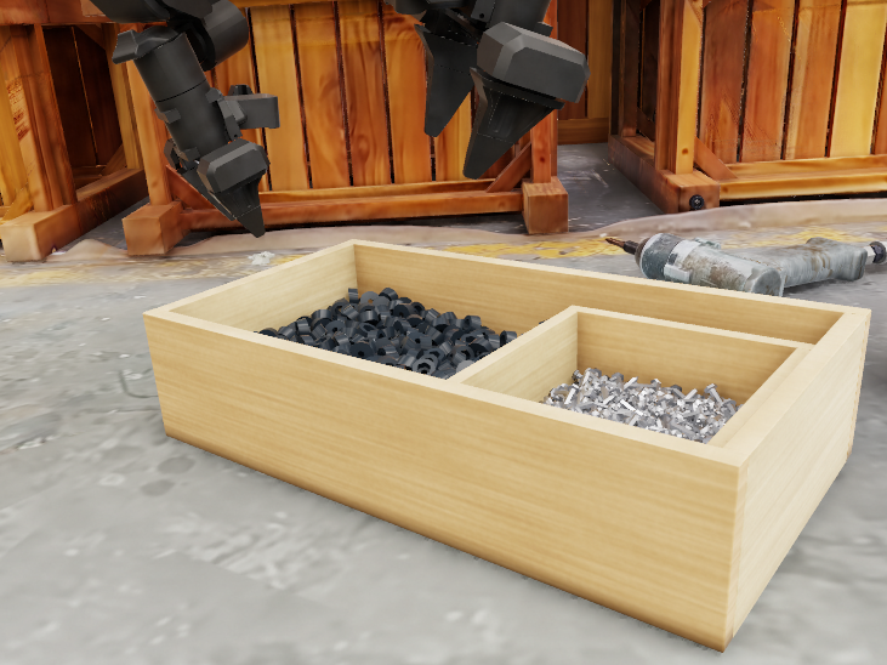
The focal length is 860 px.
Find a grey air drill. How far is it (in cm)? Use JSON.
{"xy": [745, 267], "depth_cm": 67.9}
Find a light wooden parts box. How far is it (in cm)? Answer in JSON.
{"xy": [681, 544], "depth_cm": 33.7}
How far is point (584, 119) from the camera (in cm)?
151.4
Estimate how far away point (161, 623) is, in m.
0.39
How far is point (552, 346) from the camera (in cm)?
47.8
